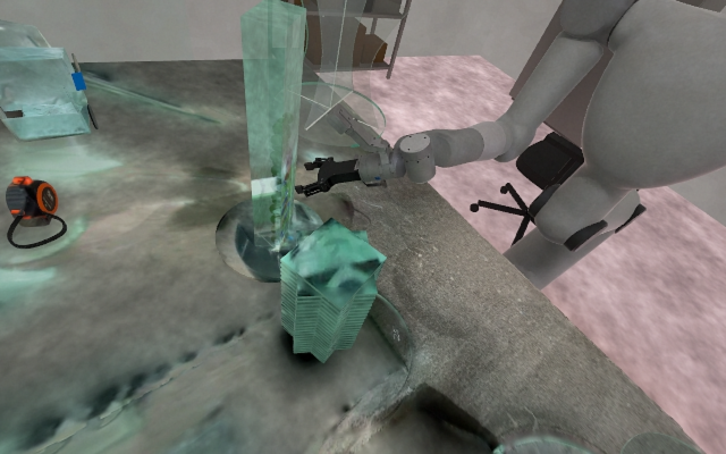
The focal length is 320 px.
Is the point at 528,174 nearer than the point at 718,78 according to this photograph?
No

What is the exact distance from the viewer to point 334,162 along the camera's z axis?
715 millimetres

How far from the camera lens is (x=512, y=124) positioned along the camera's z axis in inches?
30.58

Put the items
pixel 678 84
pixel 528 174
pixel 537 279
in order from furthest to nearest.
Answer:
pixel 528 174 > pixel 537 279 > pixel 678 84

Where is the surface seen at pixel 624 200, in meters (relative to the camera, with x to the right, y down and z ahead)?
(0.729, -0.074, 0.904)

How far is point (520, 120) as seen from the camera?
76.6 cm

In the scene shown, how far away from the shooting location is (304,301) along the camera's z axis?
36.5 cm

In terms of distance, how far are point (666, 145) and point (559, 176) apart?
3.327 feet

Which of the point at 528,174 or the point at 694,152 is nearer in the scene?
the point at 694,152

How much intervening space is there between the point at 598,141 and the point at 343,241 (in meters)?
0.58

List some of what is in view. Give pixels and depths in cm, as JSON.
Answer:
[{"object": "tall green column", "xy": [250, 224], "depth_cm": 63.2}]

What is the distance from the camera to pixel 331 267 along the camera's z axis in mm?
379

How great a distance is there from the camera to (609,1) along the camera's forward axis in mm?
598

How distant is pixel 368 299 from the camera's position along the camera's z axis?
384 mm

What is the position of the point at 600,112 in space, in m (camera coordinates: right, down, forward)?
(0.458, -0.220, 0.625)

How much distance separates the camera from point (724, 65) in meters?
0.48

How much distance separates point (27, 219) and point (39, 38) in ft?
1.54

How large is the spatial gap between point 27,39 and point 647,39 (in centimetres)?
121.7
